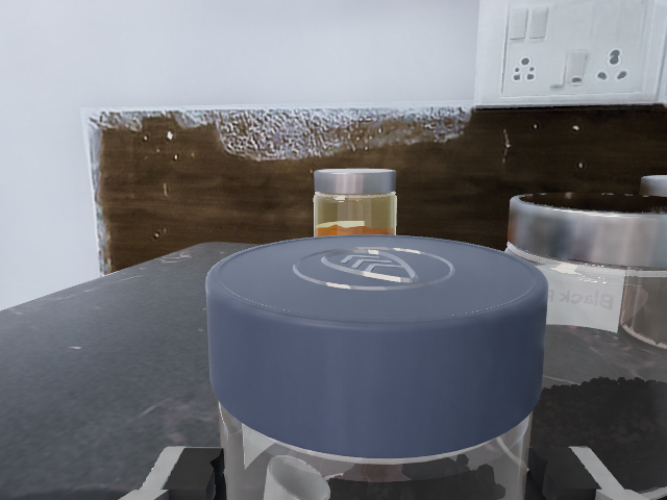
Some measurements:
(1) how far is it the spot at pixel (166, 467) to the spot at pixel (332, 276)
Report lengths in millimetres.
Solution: 59
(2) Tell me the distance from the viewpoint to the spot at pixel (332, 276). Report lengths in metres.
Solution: 0.115
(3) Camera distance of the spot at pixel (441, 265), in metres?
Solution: 0.125
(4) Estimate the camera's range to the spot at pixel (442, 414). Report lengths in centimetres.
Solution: 8.7
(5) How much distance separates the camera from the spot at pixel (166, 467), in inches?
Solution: 4.3
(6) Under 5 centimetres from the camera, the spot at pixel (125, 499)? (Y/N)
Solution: N
